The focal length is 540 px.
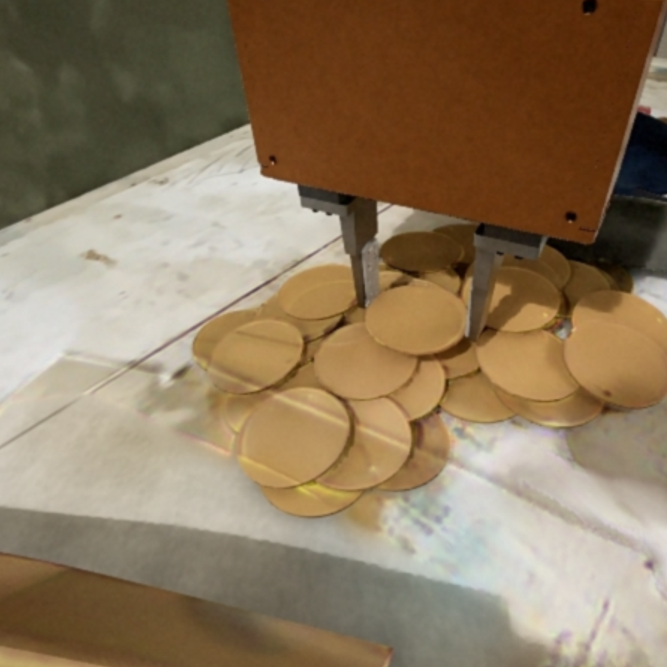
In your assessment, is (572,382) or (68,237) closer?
(572,382)

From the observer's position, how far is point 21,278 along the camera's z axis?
40.1 centimetres

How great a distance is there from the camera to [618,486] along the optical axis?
239 mm

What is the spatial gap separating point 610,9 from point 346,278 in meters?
0.214

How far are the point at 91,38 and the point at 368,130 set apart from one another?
0.369 meters

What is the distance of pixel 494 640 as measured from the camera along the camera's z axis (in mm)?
198

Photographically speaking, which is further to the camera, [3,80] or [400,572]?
[3,80]

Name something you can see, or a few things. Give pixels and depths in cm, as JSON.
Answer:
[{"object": "tan disc", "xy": [429, 313], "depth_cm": 29.7}]

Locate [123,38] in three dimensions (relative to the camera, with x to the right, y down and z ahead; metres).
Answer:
(-0.185, -0.261, 0.479)

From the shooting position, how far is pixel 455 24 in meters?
0.177

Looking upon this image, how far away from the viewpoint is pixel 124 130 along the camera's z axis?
0.516 meters

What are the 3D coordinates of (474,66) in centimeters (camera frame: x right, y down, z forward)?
(4.8, -9.1, 18.2)

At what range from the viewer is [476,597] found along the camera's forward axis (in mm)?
210

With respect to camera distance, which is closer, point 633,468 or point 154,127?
point 633,468

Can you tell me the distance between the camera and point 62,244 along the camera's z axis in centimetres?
43.3

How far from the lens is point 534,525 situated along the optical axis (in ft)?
0.751

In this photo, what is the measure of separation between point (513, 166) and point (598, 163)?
2.9 cm

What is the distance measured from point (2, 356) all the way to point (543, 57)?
1.106 ft
